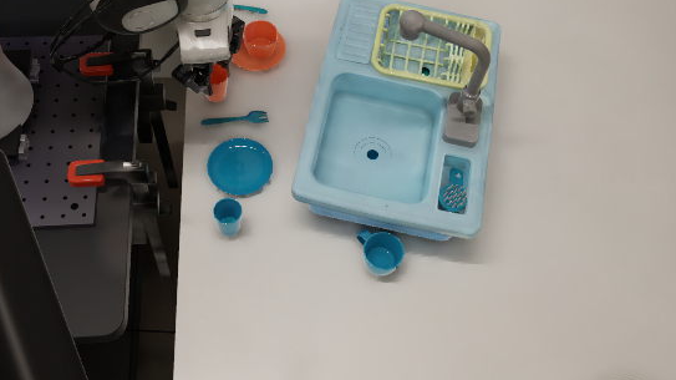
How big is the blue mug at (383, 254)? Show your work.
Physical span ≈ 6.2 cm
Opposite edges: (377, 233), (389, 273)
Span in the image = √((389 - 377)² + (273 - 233)²) = 42 px
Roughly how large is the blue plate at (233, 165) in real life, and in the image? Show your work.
Physical span ≈ 10.0 cm
Opposite edges: (206, 166), (272, 166)
Span in the image = 272 - 206 = 66 px
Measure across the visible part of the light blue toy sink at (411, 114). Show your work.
Physical span ≈ 26.8 cm
Opposite edges: (313, 94), (491, 132)
Span in the image = √((491 - 313)² + (132 - 94)²) = 182 px
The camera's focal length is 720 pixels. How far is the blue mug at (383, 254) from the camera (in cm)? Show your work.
Depth = focal length × physical span / span in the image = 720 × 6.2 / 42 = 106.3 cm
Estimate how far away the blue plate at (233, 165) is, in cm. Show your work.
Depth = focal length × physical span / span in the image = 720 × 10.0 / 66 = 109.1 cm
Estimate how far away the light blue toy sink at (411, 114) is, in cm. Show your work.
Depth = focal length × physical span / span in the image = 720 × 26.8 / 182 = 106.0 cm
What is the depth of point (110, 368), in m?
1.389
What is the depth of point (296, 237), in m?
1.063
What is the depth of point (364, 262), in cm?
105.1
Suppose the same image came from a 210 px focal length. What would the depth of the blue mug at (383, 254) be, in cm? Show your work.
Depth = focal length × physical span / span in the image = 210 × 6.2 / 42 = 31.0 cm
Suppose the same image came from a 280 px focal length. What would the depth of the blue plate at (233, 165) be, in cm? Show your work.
Depth = focal length × physical span / span in the image = 280 × 10.0 / 66 = 42.4 cm
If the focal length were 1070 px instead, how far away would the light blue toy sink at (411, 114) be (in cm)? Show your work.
Depth = focal length × physical span / span in the image = 1070 × 26.8 / 182 = 157.6 cm
